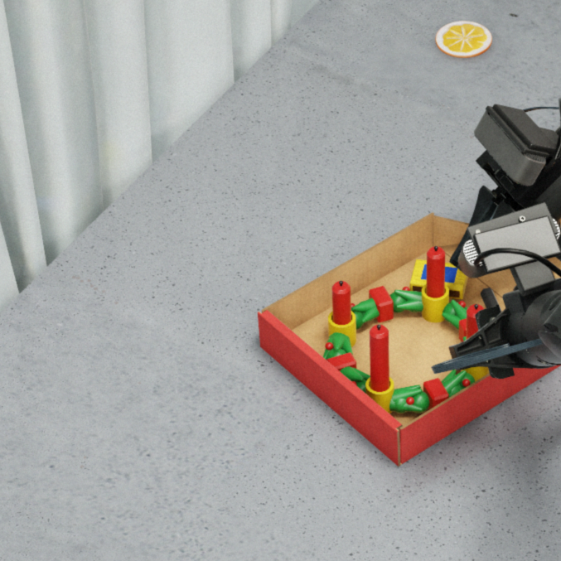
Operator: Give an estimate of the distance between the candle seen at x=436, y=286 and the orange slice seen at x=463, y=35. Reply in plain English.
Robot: Measured in 3D, the distance from the candle seen at x=436, y=286 to the orange slice seen at x=463, y=35 is 1.3ft.
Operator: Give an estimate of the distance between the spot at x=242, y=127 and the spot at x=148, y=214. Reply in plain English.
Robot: Measured in 3D, the distance from the spot at x=242, y=127 to the spot at x=148, y=214 is 0.5ft.
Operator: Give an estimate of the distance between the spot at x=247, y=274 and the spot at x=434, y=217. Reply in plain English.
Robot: Measured in 3D, the distance from the spot at x=247, y=274 to the spot at x=434, y=217 is 0.6ft.
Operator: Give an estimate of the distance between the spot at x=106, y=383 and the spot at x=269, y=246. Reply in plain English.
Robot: Measured in 3D, the distance from the spot at x=106, y=383 to the spot at x=269, y=246 is 0.7ft.
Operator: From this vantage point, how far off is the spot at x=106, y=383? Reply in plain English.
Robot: From the viewpoint of this photo, the spot at x=106, y=383 is 7.5ft away.
